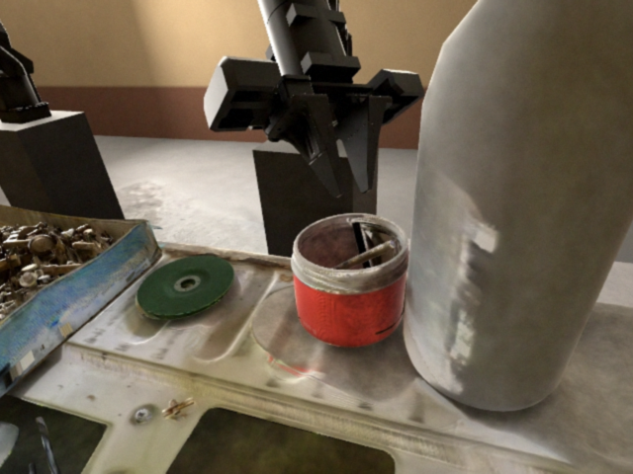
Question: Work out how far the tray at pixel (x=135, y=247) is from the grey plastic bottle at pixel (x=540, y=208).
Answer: 40.3 centimeters

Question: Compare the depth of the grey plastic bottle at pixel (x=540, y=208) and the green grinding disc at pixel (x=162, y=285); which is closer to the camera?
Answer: the grey plastic bottle

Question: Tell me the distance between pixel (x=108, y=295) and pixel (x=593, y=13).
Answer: 43.7 centimeters

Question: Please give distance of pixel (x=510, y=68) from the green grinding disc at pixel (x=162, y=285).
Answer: 36.0 centimeters

